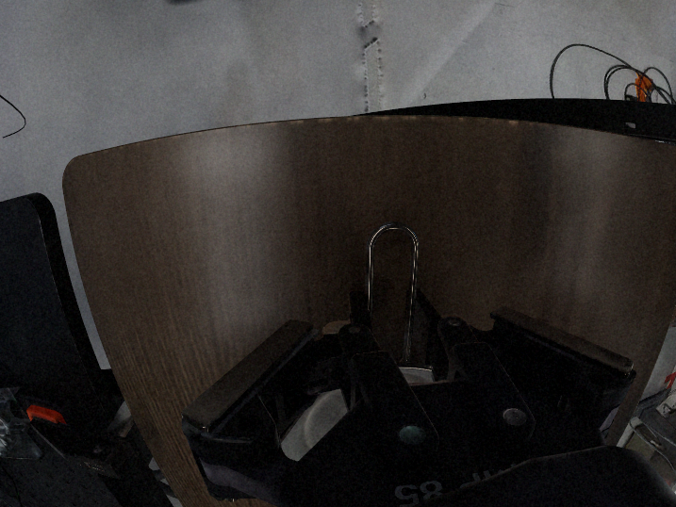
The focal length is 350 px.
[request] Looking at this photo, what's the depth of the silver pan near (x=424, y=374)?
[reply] 6.9 in.
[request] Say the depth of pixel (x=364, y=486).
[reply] 2.4 in.
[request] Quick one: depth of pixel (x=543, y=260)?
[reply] 7.0 in.
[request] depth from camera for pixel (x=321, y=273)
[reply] 6.9 in.
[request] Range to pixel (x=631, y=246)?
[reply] 7.0 in.
